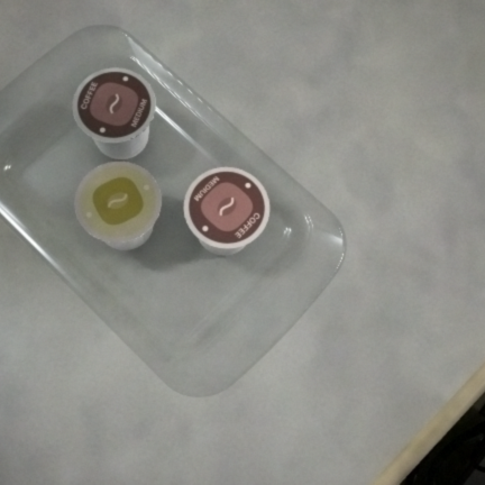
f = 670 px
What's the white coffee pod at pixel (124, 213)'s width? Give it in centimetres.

5

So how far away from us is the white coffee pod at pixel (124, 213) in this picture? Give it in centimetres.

39

